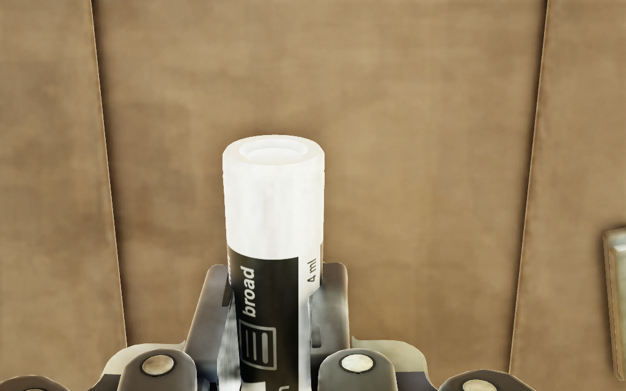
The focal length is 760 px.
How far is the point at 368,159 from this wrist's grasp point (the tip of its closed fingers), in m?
0.04

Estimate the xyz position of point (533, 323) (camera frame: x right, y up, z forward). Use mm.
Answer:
(57, -33, 194)

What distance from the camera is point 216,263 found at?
18.9 centimetres

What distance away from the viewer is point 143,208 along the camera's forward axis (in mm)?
182

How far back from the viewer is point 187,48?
169 millimetres

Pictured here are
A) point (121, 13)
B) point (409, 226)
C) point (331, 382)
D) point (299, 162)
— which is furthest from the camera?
point (409, 226)

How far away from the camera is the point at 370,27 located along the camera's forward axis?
17.0 centimetres

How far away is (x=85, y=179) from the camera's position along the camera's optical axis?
0.573ft

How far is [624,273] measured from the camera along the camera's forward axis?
182 mm

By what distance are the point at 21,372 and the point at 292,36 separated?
0.357 ft

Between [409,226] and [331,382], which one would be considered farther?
[409,226]

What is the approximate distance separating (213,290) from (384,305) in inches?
2.58

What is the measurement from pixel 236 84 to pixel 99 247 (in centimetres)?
5.1

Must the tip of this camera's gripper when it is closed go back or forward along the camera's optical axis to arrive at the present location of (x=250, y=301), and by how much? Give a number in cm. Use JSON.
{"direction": "back", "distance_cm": 2.0}

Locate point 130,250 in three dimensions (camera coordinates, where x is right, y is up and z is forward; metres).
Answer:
(-0.045, -0.013, 0.186)

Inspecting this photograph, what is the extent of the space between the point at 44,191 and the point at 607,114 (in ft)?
0.43

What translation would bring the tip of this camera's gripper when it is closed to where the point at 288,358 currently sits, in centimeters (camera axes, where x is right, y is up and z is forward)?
(0.3, -0.8, -1.6)

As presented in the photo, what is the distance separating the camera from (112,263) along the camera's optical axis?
18.3 cm

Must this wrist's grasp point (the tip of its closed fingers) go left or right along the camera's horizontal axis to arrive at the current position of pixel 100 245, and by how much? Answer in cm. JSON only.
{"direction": "left", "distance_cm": 4.4}

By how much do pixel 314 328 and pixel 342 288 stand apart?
1.6 centimetres

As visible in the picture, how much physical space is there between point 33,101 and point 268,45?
0.176 ft

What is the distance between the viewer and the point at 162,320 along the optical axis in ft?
0.63

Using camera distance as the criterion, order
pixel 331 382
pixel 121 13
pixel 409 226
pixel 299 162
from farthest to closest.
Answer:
pixel 409 226
pixel 121 13
pixel 299 162
pixel 331 382

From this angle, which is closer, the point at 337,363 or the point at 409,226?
the point at 337,363

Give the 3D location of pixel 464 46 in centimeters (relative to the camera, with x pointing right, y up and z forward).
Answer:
(3.5, 3.4, 17.2)

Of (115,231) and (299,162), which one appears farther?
(115,231)

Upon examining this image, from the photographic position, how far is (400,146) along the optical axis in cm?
18.0
